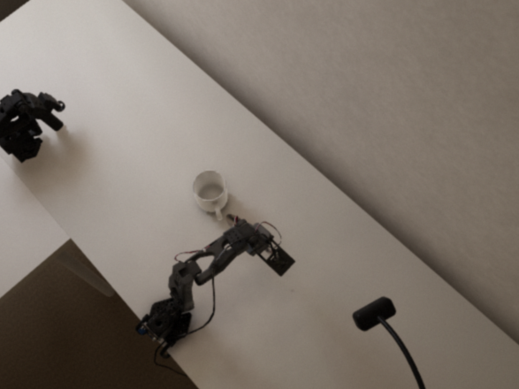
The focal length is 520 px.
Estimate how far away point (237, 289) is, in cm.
128.5
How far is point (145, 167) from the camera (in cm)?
143.2
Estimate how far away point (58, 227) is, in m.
1.394
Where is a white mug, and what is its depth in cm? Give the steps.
Location: (213, 186)
Edge pixels: (209, 169), (209, 211)
Apparent span = 211 - 169 = 42 px
Real span ~ 11.1 cm
Distance from the camera = focal length * real span / apparent span = 520 * 11.1 / 42 = 137.4 cm
